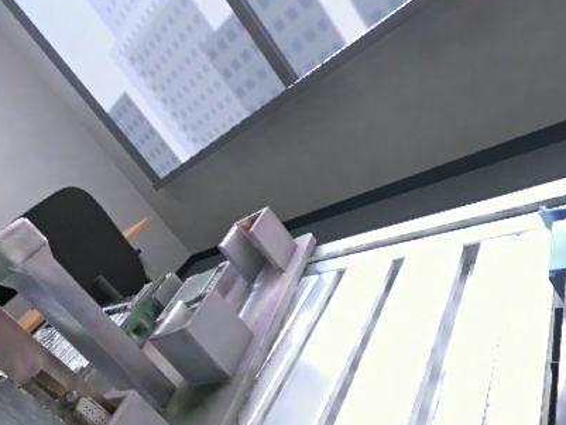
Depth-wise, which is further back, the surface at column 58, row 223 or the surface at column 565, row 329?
surface at column 58, row 223
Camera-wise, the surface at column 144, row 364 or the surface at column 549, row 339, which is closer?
surface at column 549, row 339
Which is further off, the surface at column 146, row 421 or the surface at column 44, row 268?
surface at column 44, row 268
